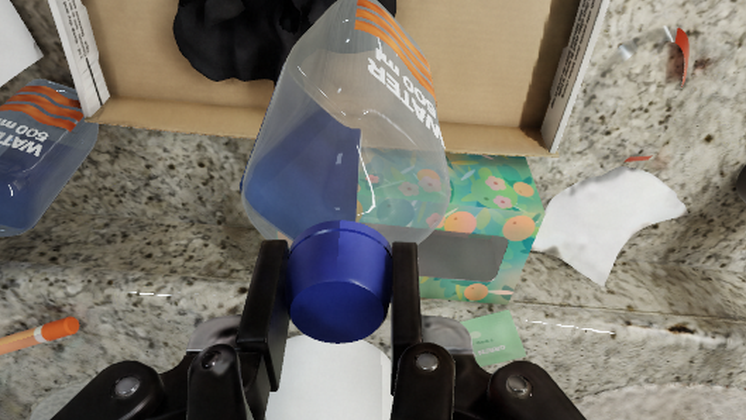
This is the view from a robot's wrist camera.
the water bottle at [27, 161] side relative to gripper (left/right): Left.
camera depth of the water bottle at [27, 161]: 0.376 meters.
